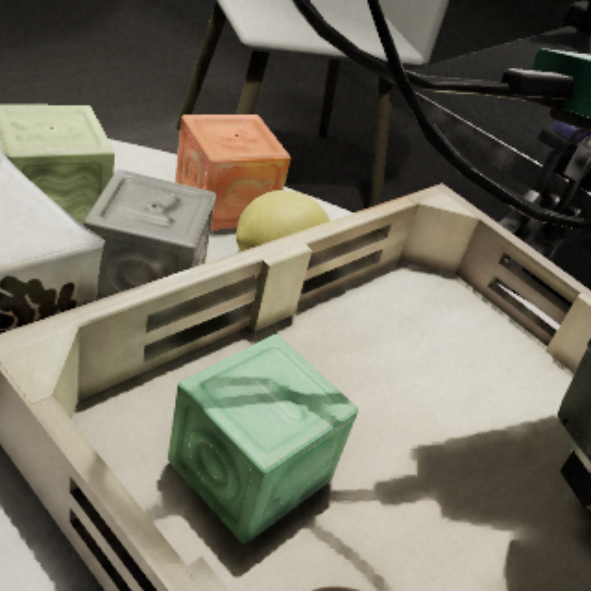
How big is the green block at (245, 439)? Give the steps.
Physical span ≈ 7.3 cm
Endpoints: (192, 487), (319, 373)
Span in the image = √((319 - 192)² + (487 - 373)²) = 171 px
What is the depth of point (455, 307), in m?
0.455
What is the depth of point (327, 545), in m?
0.301
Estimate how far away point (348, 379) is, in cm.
37.9
